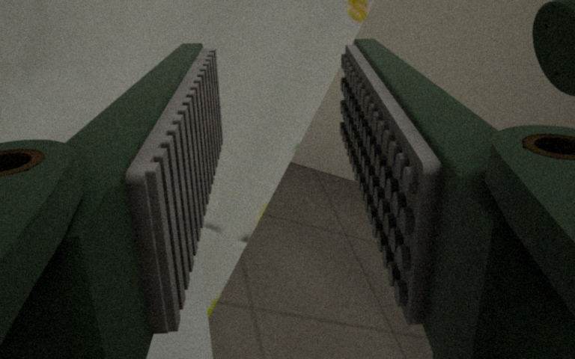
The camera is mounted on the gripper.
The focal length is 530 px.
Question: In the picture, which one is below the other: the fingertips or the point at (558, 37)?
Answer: In the picture, the fingertips are below the point at (558, 37).

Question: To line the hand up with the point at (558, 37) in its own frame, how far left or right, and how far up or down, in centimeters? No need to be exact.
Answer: The alignment correction needed for the point at (558, 37) in the tool frame is 25 cm right and 5 cm down.

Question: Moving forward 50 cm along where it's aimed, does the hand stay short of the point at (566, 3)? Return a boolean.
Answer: false

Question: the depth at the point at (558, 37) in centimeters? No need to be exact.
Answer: Estimated at 47 cm.

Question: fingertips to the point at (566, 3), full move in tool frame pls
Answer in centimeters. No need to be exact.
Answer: The gripper should go 25 cm right, 2 cm down and 35 cm forward.

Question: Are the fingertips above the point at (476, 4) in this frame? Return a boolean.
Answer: False.

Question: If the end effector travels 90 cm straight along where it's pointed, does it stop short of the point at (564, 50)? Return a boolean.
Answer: false

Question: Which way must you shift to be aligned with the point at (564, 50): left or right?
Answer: For the point at (564, 50), it's right.

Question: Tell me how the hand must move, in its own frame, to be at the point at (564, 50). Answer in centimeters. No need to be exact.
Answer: The fingertips will meet the point at (564, 50) after a gripper-frame move of 25 cm right, 6 cm down and 35 cm forward.

